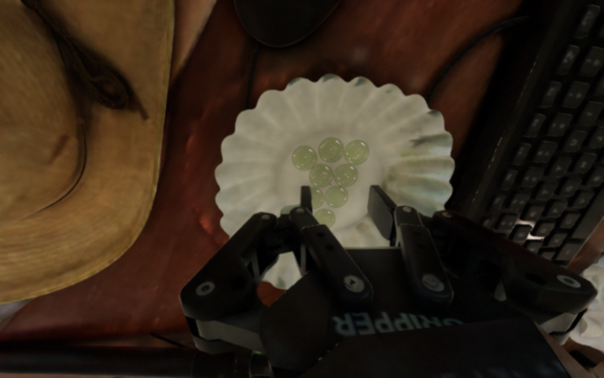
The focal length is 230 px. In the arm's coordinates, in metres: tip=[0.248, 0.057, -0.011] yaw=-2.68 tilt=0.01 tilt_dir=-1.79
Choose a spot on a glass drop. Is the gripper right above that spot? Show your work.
Glass drop: at (322, 179)
Where the gripper would land: (336, 190)
Offset right in the picture ≈ -0.012 m
Offset up in the picture ≈ 0.010 m
Picture right, in the arm's axes = (cos(yaw), sin(yaw)) = (cos(-2.68), sin(-2.68)) = (-0.895, -0.445)
Picture up, in the arm's axes = (-sin(yaw), cos(yaw)) = (0.445, -0.895)
Move = offset right × picture right + offset up × picture up = -0.012 × (-0.895, -0.445) + 0.010 × (0.445, -0.895) = (0.015, -0.004) m
Goal = tip + move = (0.248, 0.057) + (0.015, -0.004) = (0.263, 0.053) m
Distance to move = √(0.015² + (-0.004)²) = 0.016 m
Lined up (within 0.02 m)? 0.016 < 0.02, so yes
